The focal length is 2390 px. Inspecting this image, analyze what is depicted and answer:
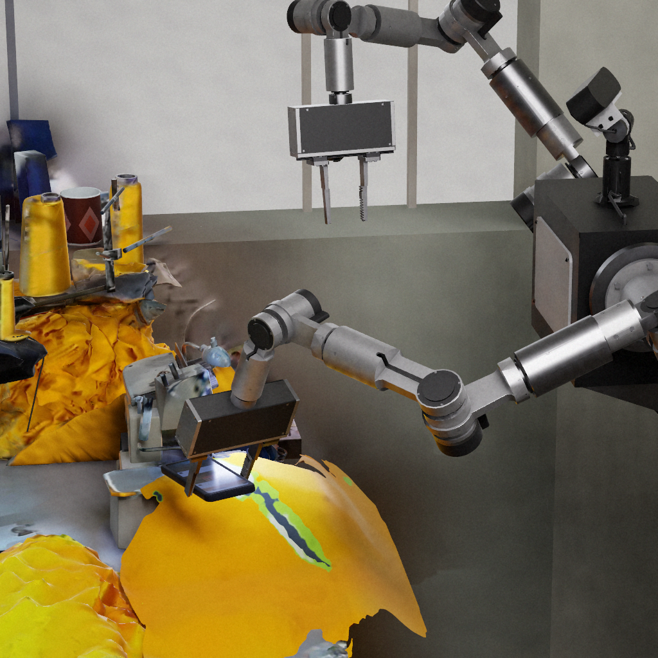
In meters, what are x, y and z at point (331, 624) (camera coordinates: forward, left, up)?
(3.329, -0.004, -0.412)

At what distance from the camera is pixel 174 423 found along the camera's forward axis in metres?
3.646

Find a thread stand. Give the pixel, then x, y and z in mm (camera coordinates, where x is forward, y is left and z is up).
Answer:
[53,303], at (3955, 456, 42)

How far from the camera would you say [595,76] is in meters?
3.411

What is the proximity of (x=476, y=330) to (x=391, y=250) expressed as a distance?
0.752 feet

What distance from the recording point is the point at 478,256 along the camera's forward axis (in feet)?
14.450

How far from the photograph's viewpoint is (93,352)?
3.974 metres

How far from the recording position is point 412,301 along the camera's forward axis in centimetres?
441.5

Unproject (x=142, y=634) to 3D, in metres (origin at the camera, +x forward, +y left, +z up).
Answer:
(3.272, 0.255, -0.418)

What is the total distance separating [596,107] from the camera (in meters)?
3.350

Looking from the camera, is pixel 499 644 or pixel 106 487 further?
pixel 499 644

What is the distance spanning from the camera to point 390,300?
4409 millimetres

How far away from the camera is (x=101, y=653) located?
10.395 feet

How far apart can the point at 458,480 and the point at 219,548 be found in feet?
3.734

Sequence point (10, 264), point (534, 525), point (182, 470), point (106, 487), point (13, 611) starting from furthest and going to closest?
point (534, 525) > point (10, 264) > point (106, 487) > point (182, 470) > point (13, 611)

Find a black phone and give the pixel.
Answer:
(209, 487)

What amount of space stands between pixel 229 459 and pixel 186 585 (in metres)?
0.313

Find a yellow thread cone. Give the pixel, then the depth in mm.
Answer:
[44,234], 3951 mm

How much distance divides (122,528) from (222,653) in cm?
40.0

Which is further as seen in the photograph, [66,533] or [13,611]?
[66,533]
